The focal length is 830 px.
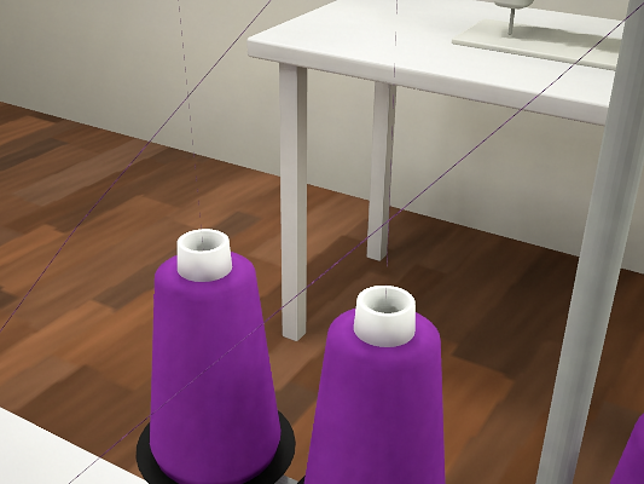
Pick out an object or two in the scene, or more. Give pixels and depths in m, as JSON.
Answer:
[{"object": "purple thread cone", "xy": [204, 297], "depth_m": 0.378}]

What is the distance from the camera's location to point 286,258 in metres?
1.926

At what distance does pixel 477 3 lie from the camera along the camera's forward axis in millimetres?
1952

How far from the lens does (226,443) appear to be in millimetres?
409

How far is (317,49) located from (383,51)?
129 mm

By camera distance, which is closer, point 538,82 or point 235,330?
point 235,330

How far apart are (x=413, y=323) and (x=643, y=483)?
0.104 metres

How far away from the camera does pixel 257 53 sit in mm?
1685

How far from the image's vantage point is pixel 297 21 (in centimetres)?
179.8

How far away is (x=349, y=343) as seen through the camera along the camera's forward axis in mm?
347

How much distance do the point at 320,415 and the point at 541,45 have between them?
4.589 ft

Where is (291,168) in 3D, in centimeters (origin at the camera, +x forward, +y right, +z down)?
(180.6, -6.6, -15.8)

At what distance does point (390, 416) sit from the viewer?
0.344m

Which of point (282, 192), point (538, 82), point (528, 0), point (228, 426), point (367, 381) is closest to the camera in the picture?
point (367, 381)

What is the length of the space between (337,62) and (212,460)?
1273mm

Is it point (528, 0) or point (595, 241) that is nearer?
point (595, 241)

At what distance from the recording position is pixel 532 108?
1.441 m

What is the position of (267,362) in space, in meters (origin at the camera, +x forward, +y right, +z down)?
(0.418, -0.027, 0.060)
